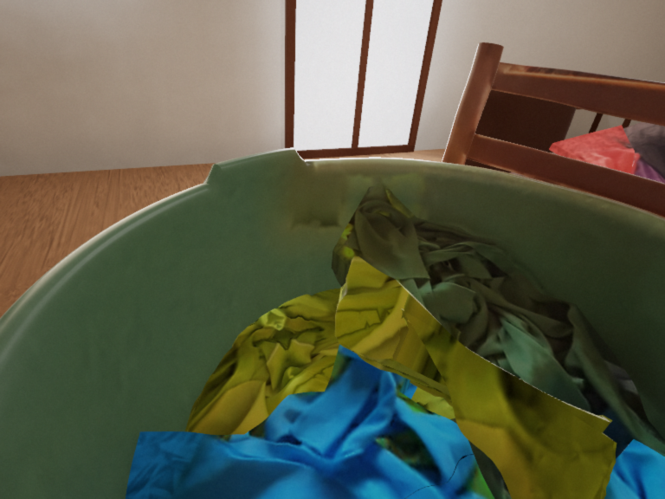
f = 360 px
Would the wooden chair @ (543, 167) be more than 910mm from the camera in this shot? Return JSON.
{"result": false}
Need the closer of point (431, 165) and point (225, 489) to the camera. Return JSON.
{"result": "point (225, 489)"}
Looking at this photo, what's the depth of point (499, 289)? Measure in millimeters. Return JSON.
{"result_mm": 382}
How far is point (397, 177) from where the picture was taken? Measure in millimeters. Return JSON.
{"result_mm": 453}
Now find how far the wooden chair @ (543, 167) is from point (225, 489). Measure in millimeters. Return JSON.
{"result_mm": 449}
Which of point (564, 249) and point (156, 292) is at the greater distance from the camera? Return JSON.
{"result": "point (564, 249)"}
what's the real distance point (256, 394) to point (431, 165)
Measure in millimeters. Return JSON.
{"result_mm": 326}
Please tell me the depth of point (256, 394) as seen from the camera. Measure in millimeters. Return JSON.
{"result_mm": 323}
